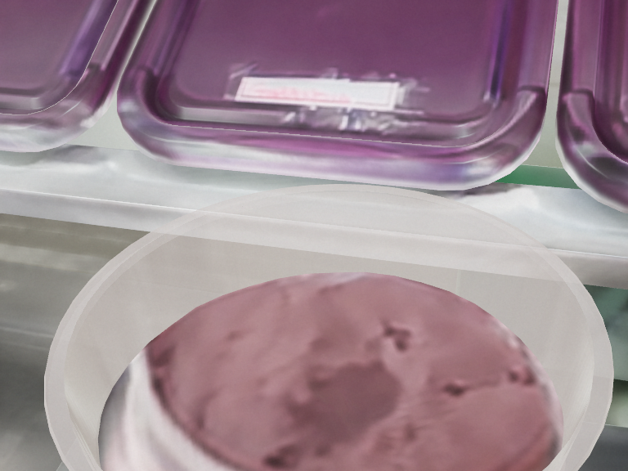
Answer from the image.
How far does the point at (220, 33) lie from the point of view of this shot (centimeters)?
23.2 centimeters from the camera.
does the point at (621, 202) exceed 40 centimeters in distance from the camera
No
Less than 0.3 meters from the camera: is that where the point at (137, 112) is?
Yes
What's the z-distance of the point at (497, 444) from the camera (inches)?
4.2 inches or so.
